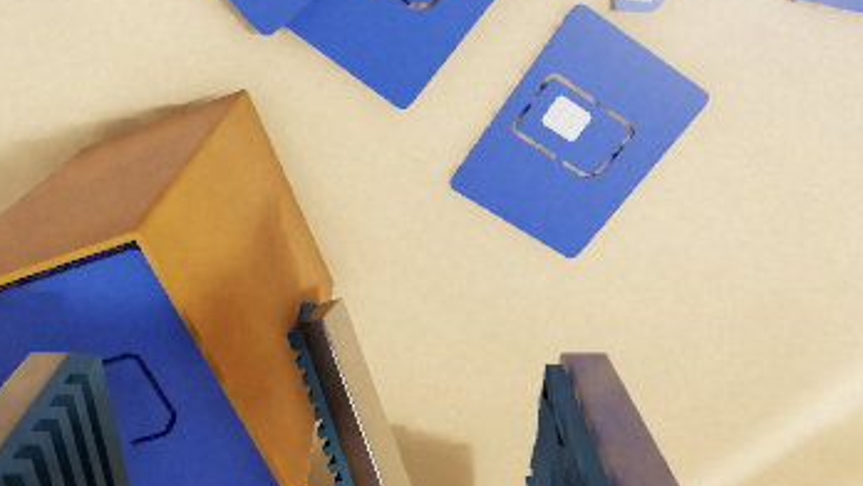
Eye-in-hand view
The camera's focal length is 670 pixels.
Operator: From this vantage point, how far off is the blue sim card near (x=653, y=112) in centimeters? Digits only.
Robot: 17.1
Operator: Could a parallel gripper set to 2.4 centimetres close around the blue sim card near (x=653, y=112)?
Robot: No
